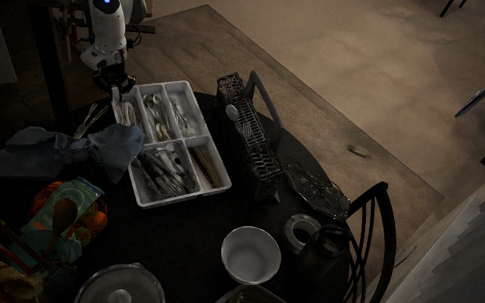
### Please report the distance between the lens and the dishwasher cutlery basket at (233,133). Round it.
4ft

### Which sits closer to the camera, the white cutlery tray at (167,91) or the chair at (391,244), in this frame?
the chair

### what is distance of the white bowl at (250,244) to the camera
Round it.
4ft

### What's the z-distance of the spoon at (161,132) from the camera? Round it.
4ft

